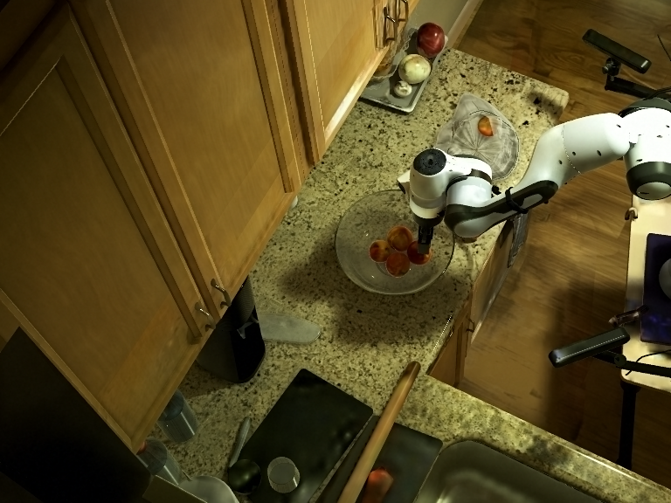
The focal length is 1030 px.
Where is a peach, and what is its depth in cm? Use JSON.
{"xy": [399, 236], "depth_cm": 256.5}
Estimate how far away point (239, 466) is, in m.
2.369
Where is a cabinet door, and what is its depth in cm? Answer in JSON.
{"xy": [319, 33], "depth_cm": 191.4}
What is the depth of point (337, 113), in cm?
217.9
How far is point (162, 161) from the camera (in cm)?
152.9
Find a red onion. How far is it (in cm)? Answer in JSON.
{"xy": [433, 44], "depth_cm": 282.0}
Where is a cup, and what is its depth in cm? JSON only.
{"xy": [277, 468], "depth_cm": 232.6}
